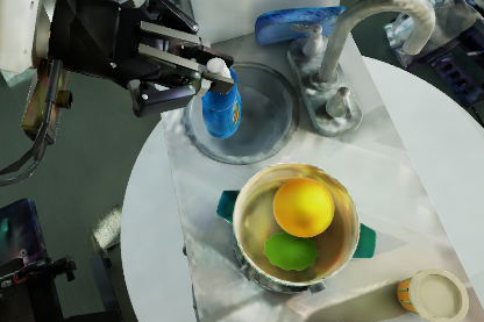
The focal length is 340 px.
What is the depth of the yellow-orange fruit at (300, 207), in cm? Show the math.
Actual size ~ 6.0 cm
Edge pixels: (273, 207), (333, 207)
Size in pixels = 333 - 273 = 60 px
Distance = focal length * actual size / size in pixels = 340 * 6.0 / 60 = 34.0 cm
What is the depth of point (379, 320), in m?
0.37
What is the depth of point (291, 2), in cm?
49.0
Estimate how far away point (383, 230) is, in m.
0.40
